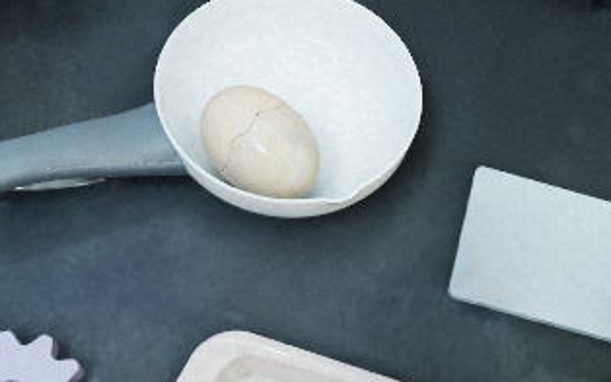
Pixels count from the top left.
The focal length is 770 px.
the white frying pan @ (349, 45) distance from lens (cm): 39.0
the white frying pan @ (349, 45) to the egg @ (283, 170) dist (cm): 9.9
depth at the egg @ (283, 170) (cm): 32.1
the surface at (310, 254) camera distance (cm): 34.3
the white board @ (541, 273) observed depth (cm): 33.7
